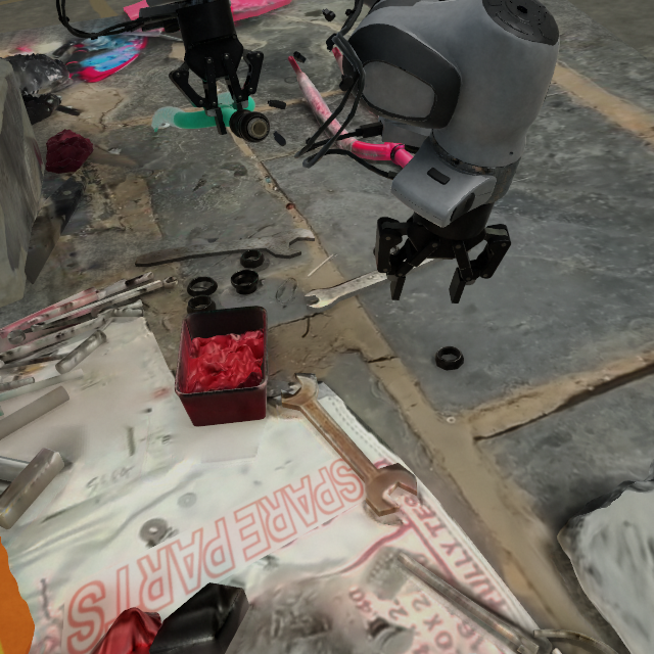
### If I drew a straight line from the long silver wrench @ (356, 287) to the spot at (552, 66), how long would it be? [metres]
~0.470 meters

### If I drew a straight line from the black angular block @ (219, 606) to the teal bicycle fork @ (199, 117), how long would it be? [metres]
~0.742 meters

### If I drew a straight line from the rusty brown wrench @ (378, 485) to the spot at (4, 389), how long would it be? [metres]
~0.478 meters

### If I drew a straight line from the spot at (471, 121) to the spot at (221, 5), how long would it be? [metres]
~0.540 meters

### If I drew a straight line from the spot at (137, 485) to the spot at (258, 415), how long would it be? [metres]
~0.150 meters

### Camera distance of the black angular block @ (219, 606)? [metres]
Around 0.724 meters.

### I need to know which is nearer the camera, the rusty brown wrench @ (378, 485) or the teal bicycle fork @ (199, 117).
I'd say the rusty brown wrench.

